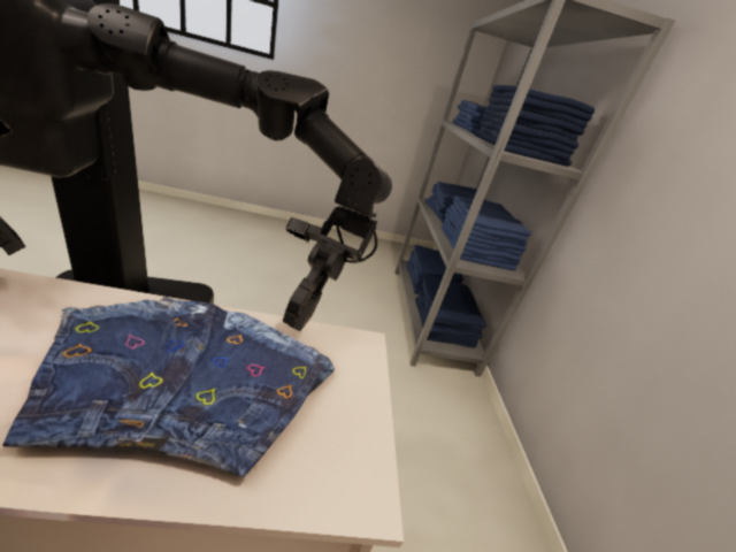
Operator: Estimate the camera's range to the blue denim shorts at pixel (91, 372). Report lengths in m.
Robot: 0.54 meters
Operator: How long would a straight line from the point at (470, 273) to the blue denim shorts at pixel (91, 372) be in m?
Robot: 1.37 meters
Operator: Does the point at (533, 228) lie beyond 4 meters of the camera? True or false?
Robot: false
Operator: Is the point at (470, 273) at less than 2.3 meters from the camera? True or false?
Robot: true
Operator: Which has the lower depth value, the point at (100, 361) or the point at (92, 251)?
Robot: the point at (100, 361)
